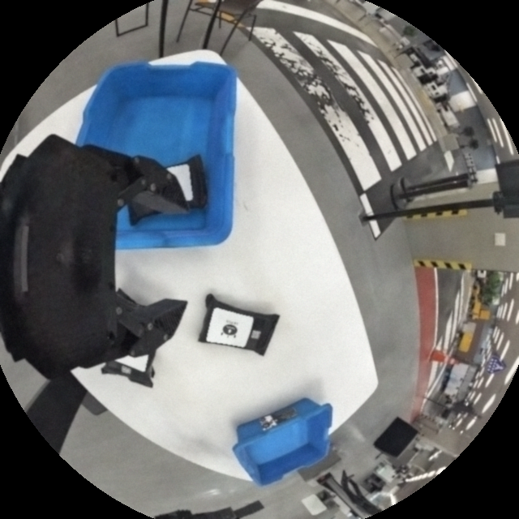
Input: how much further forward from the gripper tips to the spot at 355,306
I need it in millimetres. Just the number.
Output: 257
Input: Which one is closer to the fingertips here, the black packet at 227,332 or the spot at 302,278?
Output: black packet at 227,332
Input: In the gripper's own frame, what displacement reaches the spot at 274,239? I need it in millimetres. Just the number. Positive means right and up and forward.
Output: 95, 30, 155
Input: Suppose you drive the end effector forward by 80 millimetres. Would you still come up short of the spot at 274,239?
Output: Yes
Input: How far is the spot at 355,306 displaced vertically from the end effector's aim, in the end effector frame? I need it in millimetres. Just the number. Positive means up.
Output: -122
